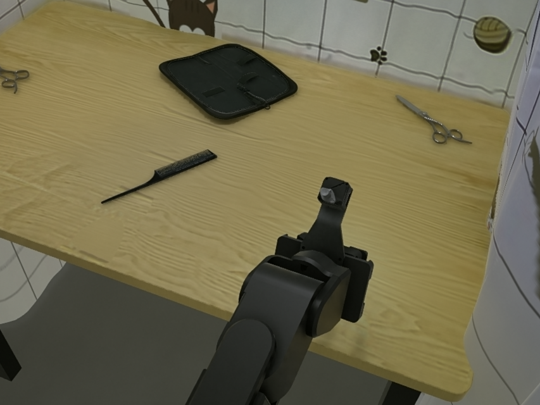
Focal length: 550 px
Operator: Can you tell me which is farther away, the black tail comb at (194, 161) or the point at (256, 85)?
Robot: The point at (256, 85).
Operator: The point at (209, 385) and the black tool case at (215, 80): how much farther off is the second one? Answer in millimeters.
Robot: Roughly 630 millimeters.
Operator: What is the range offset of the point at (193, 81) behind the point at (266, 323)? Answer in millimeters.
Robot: Roughly 597 millimeters.
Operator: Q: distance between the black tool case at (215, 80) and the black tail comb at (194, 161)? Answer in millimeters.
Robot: Roughly 228 millimeters.
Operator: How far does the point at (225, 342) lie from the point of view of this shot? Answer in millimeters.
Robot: Roughly 439 millimeters.
